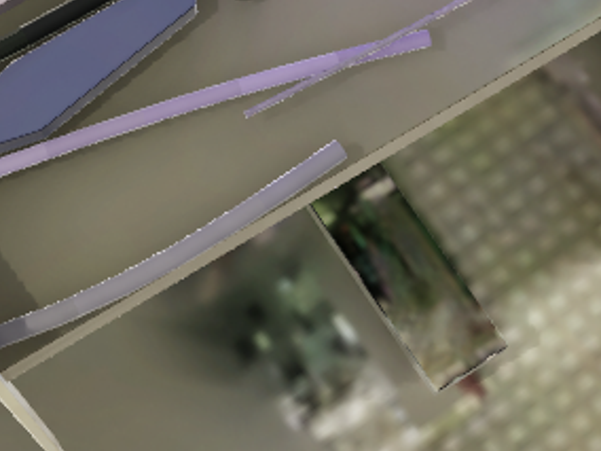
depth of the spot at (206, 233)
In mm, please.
about 648 millimeters
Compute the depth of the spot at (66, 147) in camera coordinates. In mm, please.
about 662 millimeters
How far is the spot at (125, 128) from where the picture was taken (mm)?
about 666 millimeters
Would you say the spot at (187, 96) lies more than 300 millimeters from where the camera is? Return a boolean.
true
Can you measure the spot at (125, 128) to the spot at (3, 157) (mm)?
about 56 millimeters
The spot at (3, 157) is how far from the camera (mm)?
about 660 millimeters
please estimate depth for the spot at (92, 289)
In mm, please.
about 641 millimeters
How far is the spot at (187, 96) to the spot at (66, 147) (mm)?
about 59 millimeters
